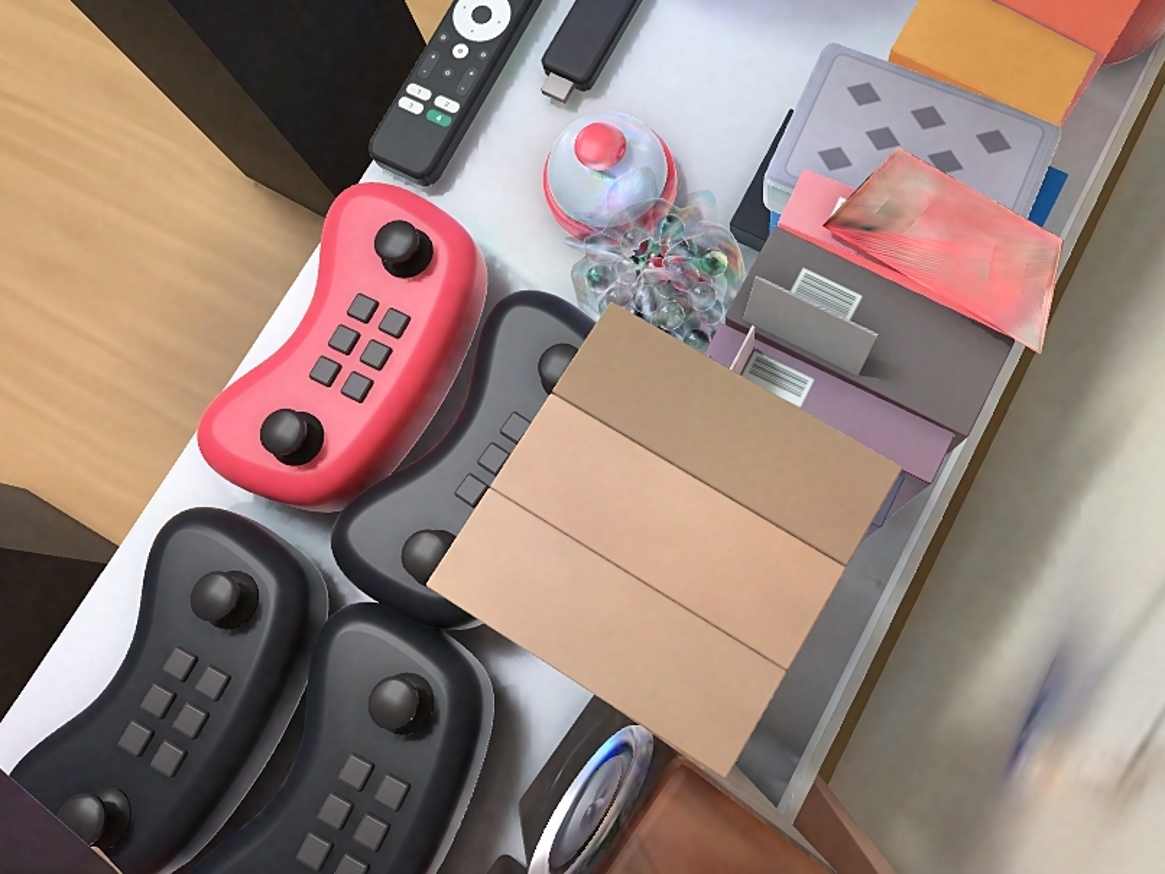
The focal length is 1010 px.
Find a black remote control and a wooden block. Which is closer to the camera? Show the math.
Black remote control: pixel (460, 81), depth ≈ 49.4 cm
Wooden block: pixel (525, 561), depth ≈ 21.6 cm
Comparison: 21.6 < 49.4
Answer: wooden block
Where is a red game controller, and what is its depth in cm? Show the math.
Location: (360, 321)
Edges: (267, 498), (444, 210)
Size in pixels = √((444 − 267)² + (498 − 210)²) = 338 px
Real size ≈ 14.7 cm
Distance from the camera = focal length × real size ÷ size in pixels = 1010 × 14.7 ÷ 338 = 43.9 cm
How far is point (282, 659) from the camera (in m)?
0.410
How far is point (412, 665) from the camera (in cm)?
40.6
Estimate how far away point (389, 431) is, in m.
0.432
